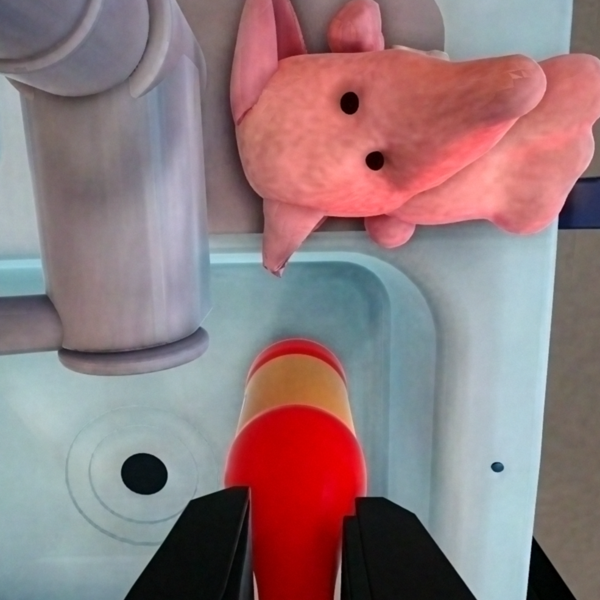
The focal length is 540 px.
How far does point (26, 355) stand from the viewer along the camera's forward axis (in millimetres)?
196

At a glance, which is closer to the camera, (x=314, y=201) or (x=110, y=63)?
(x=110, y=63)

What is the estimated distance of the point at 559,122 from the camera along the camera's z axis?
0.095 metres

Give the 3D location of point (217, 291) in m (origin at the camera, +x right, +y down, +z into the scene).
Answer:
(-0.030, -0.003, 0.191)

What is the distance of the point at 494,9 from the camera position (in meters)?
0.122

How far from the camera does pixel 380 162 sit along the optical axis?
0.090m

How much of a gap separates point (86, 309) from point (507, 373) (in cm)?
10.7

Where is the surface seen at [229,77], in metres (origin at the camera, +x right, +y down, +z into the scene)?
(-0.015, -0.048, 0.115)

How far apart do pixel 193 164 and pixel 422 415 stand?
0.103 metres

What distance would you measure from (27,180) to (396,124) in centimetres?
9.3

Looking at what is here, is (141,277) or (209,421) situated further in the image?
(209,421)

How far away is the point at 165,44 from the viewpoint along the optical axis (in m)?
0.077

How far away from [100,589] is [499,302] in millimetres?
195

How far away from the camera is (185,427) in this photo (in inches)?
8.04

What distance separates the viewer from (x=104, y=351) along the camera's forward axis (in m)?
0.084

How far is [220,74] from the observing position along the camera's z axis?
0.115 meters

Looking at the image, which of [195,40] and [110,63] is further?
[195,40]
